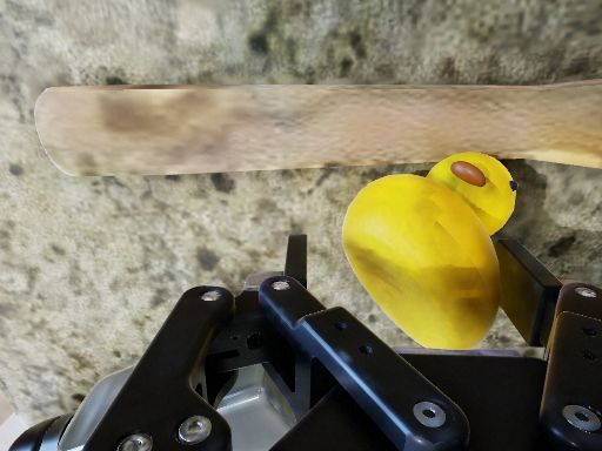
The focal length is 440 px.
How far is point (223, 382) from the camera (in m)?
0.12
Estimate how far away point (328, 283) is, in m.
0.21
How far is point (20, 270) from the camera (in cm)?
21.4
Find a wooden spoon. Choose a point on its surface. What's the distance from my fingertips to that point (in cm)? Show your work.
Where the fingertips would meet: at (395, 250), depth ≈ 17.4 cm
Wooden spoon: at (509, 125), depth ≈ 15.8 cm
Forward = object depth − fingertip depth = 15.8 − 17.4 = -1.6 cm
Right of the fingertips ≈ 3.8 cm
Down from the fingertips ≈ -4.6 cm
Total distance = √(forward² + right² + down²) = √((-1.6)² + 3.8² + (-4.6)²) = 6.2 cm
